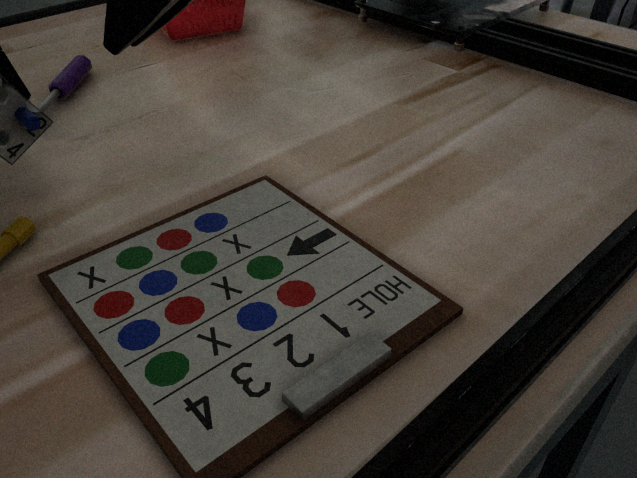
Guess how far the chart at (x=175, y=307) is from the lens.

32.9 centimetres

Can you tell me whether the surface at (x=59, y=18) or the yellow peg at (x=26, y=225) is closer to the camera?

the yellow peg at (x=26, y=225)

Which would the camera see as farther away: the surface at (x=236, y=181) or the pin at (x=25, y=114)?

the surface at (x=236, y=181)

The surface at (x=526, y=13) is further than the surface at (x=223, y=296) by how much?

41.7 centimetres

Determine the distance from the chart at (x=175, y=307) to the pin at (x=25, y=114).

16.5 centimetres

